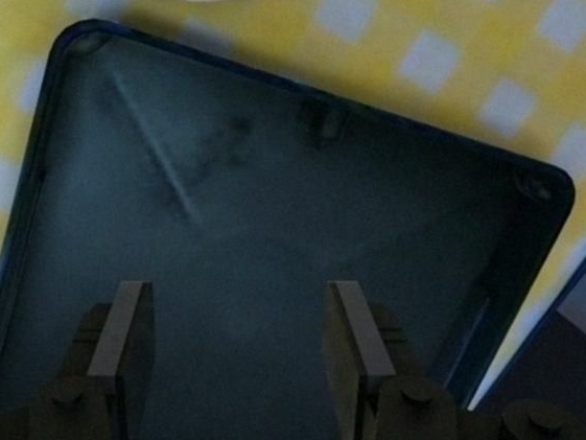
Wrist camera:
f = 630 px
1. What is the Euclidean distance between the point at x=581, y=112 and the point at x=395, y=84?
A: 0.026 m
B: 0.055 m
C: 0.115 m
C
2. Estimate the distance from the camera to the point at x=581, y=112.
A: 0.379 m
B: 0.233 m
A
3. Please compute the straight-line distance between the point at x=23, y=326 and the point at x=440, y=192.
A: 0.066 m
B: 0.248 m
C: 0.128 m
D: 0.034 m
B
